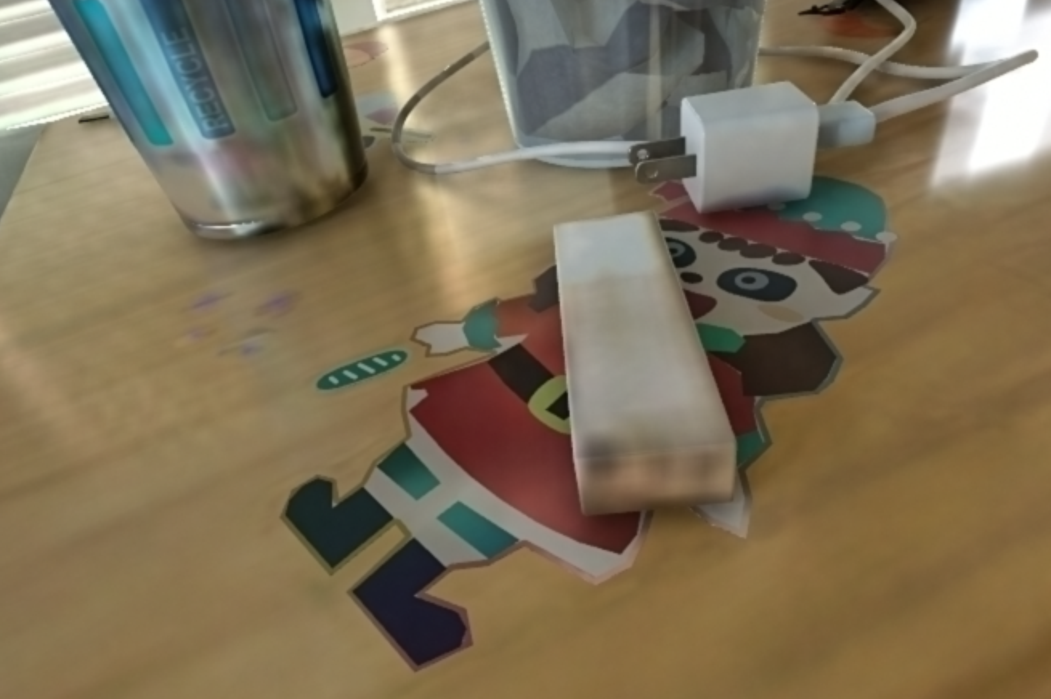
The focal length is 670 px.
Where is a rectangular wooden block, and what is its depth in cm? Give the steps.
Pixel: (644, 403)
Edges: (566, 368), (705, 355)
Span in the image = √((705 − 566)² + (368 − 355)²) = 140 px
Physical span ≈ 2.4 cm
Depth = focal length × physical span ÷ span in the image = 670 × 2.4 ÷ 140 = 11.5 cm
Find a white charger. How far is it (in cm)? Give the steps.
Pixel: (759, 167)
Edges: (744, 88), (761, 204)
Span in the image = √((761 − 744)² + (204 − 88)²) = 117 px
Physical span ≈ 3.2 cm
Depth = focal length × physical span ÷ span in the image = 670 × 3.2 ÷ 117 = 18.3 cm
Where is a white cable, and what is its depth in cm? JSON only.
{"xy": [971, 79], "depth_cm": 17.3}
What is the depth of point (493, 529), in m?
0.113
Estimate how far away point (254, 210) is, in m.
0.213
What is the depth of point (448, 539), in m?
0.113
